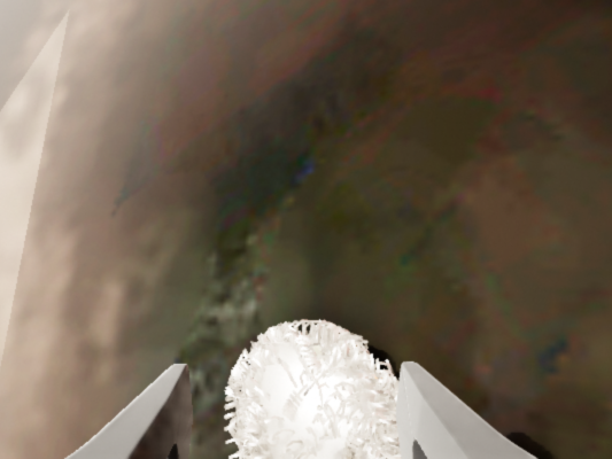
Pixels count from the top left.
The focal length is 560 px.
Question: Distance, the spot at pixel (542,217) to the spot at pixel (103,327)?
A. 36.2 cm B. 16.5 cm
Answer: B. 16.5 cm

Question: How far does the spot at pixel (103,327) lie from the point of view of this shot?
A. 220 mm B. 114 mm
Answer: A. 220 mm

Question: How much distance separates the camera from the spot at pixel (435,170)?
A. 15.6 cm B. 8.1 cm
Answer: A. 15.6 cm

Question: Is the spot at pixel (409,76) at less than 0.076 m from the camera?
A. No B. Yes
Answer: A. No

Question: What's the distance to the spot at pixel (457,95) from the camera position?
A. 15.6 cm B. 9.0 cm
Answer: A. 15.6 cm

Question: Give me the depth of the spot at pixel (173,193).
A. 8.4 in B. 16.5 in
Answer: A. 8.4 in

